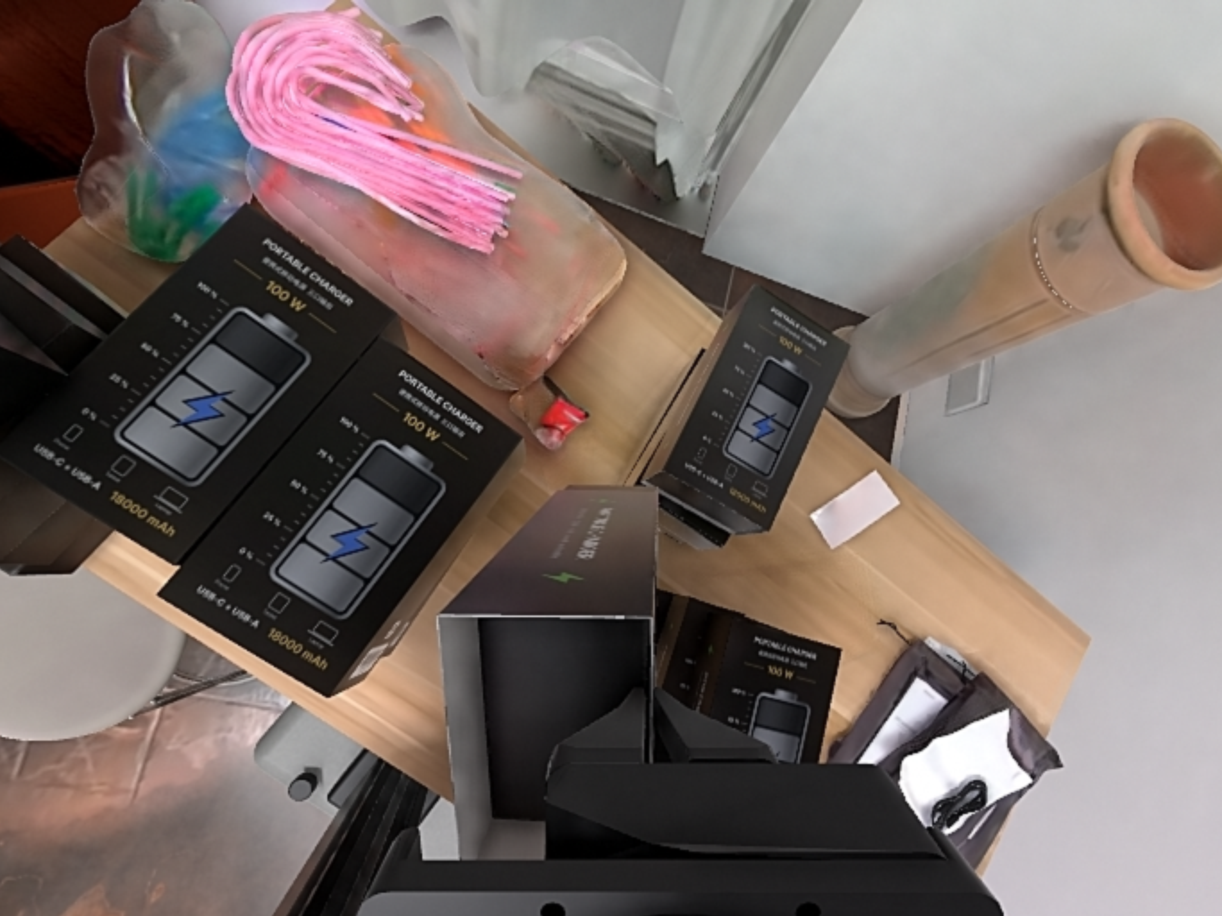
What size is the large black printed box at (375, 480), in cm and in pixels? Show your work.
Real size: about 18.0 cm
Endpoints: (248, 652), (449, 382)
Size in pixels = sqrt((449 - 248)^2 + (652 - 382)^2) = 337 px
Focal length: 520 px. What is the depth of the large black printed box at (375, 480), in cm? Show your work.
Distance = focal length * real size / size in pixels = 520 * 18.0 / 337 = 27.8 cm
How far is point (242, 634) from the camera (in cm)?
27.4
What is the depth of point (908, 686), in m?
0.623
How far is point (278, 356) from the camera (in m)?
0.290
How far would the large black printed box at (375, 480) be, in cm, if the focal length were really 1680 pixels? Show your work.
Distance = focal length * real size / size in pixels = 1680 * 18.0 / 337 = 89.7 cm
